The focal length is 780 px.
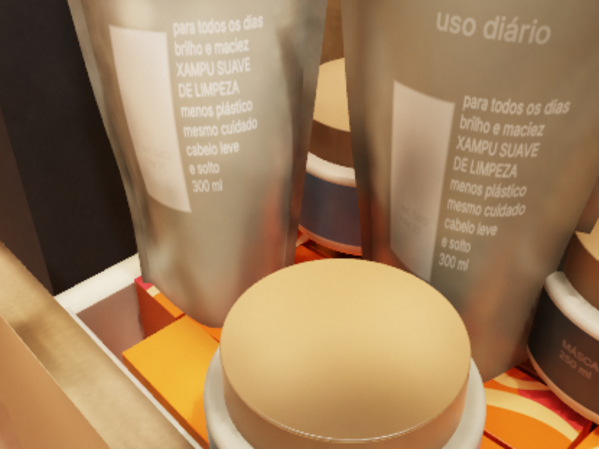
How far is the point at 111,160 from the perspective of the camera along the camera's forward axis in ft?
1.713

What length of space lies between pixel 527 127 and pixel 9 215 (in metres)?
0.378

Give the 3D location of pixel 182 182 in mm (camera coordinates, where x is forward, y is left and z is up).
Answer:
(302, 46, 16)

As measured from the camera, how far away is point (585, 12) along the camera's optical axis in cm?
22.4

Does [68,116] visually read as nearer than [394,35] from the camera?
No

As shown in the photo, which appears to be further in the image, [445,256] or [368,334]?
[445,256]

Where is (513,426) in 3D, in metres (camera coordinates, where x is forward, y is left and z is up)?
(0.296, -0.079, -0.075)

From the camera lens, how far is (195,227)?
311mm

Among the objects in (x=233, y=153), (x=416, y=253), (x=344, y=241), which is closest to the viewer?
(x=416, y=253)

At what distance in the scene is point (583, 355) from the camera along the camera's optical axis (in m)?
0.278

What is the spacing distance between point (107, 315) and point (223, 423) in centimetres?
14.4

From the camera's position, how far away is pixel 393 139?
27.0 cm

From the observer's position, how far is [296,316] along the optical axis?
246mm

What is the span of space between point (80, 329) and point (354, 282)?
0.107 metres

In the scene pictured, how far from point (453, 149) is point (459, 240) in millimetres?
33

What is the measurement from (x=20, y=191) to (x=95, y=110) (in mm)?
70

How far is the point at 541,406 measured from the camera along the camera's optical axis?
11.94 inches

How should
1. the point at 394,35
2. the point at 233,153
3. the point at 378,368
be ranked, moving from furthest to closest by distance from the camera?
the point at 233,153 > the point at 394,35 > the point at 378,368

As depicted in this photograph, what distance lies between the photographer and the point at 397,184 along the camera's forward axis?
0.276 metres

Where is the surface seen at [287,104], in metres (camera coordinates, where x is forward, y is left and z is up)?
(0.304, 0.005, 0.047)

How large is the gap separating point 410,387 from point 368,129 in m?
0.102

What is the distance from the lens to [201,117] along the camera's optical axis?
0.951ft
